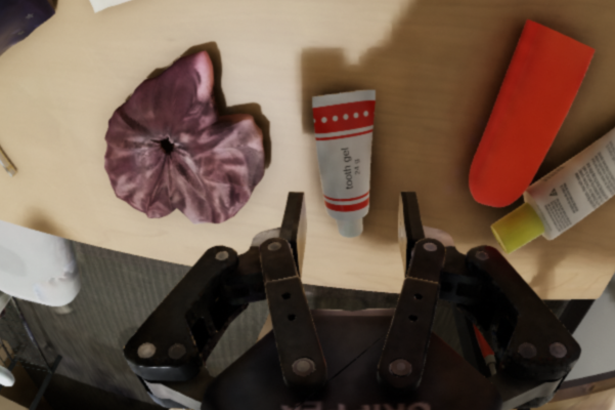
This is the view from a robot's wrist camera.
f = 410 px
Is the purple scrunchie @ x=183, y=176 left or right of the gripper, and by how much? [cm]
9.7 cm to the left.
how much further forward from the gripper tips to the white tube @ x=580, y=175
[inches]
Approximately 1.0 in.
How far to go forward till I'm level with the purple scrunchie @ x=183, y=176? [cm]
Approximately 2.9 cm.
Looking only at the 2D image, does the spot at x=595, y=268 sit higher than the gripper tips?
No.
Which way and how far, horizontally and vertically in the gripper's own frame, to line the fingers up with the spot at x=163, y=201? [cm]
11.6 cm to the left, 1.9 cm down.
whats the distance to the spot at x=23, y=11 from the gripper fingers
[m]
Approximately 0.215 m.
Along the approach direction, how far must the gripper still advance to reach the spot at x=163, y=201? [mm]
Approximately 30 mm.
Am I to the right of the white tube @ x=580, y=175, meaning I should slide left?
No.
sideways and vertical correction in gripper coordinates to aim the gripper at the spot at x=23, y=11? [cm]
18.5 cm to the left, 10.7 cm up.
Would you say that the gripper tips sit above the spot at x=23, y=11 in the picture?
No.
